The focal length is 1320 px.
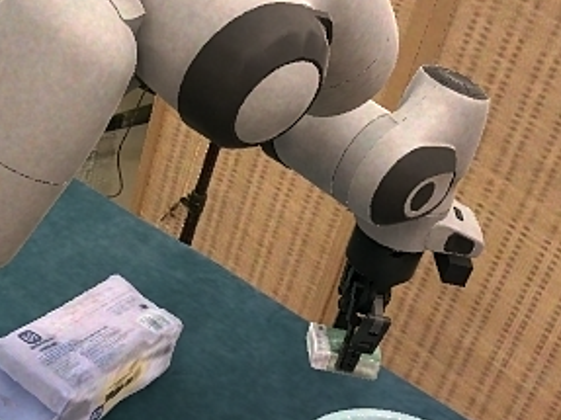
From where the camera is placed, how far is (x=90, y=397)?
1372 millimetres

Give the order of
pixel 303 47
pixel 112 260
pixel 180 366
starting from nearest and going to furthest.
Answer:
pixel 303 47, pixel 180 366, pixel 112 260

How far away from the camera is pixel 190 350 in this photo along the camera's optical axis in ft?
5.158

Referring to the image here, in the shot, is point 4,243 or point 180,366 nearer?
point 4,243

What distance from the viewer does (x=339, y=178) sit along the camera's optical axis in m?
1.206

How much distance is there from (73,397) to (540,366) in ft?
3.525

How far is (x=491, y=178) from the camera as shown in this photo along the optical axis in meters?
2.172

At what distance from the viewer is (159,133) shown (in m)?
2.592

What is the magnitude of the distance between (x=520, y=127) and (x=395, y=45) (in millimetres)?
1144

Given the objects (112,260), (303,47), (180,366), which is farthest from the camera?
(112,260)

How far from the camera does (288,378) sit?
1582mm

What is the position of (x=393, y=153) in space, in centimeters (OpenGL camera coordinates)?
(10.1, 5.1, -118.4)

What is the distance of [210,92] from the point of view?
0.812 m

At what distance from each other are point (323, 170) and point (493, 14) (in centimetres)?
96.4

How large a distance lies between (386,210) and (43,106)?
0.473 metres

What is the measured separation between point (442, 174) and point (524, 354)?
1067 millimetres

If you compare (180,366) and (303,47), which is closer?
(303,47)

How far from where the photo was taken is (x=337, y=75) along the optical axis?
0.966 m

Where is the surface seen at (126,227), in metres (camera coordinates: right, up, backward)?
(-0.206, -0.023, -1.752)

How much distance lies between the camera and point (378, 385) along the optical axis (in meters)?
1.620

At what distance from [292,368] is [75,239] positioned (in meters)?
0.333

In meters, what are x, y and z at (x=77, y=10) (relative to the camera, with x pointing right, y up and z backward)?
(-0.123, 0.121, -0.792)
